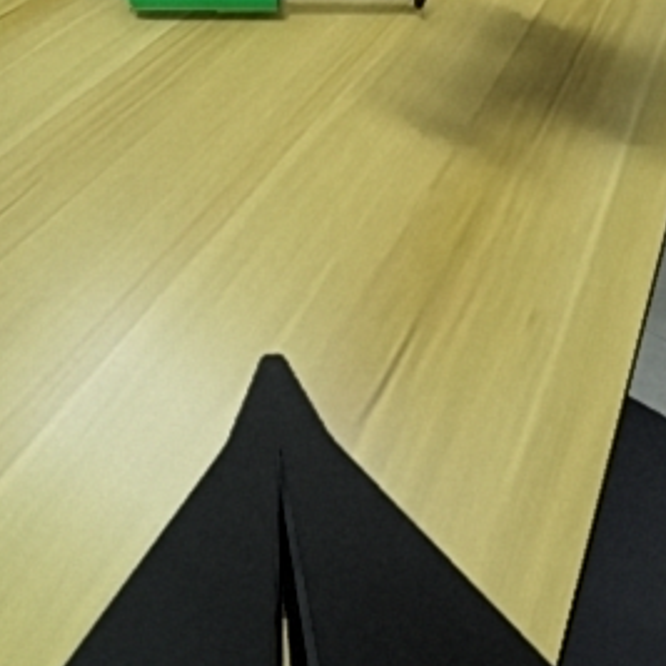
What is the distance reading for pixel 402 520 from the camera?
0.063 m

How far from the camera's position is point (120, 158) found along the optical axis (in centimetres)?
26.2

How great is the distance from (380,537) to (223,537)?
0.65 inches

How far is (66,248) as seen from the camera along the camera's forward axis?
0.793ft

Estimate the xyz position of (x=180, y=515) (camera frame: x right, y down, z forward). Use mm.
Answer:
(-18, 18, 62)

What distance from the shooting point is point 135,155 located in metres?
0.263

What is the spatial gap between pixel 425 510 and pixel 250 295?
0.116 metres

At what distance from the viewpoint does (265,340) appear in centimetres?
24.1

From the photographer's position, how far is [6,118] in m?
0.261

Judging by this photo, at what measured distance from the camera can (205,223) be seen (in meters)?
0.255

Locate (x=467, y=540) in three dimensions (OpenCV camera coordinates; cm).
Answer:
(4.7, 6.8, 22.8)

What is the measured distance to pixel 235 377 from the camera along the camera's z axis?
234mm

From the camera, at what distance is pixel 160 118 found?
0.897 ft

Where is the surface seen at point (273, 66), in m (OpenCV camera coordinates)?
(-0.044, -0.189, 0.297)
